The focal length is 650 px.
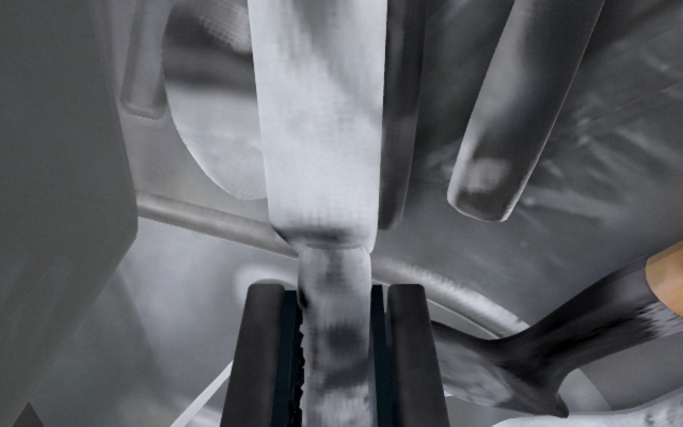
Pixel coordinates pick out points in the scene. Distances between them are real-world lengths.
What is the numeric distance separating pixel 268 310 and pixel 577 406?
0.13m

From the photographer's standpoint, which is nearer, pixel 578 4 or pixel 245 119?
pixel 578 4

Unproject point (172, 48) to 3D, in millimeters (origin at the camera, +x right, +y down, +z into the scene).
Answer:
(-39, -38, 150)

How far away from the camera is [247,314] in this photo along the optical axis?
0.10 m

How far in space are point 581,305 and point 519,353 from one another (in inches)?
0.93

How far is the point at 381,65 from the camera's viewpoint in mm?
81

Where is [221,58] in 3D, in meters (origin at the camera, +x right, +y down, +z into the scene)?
(-0.028, -0.036, 0.153)

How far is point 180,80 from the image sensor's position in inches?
6.12

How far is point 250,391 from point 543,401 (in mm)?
123

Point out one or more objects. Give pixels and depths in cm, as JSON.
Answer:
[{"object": "black spatula", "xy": [568, 343], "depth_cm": 16.5}]

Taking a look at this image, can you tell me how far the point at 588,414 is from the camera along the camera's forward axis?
19.1 cm

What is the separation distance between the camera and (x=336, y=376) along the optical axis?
0.385ft

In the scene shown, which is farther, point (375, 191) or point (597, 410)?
point (597, 410)

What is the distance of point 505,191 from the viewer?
14.5 centimetres

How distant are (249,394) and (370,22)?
52 mm

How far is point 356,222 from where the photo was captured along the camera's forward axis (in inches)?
3.83

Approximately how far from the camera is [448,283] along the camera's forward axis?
0.593 ft

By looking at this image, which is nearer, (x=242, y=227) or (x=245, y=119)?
(x=245, y=119)
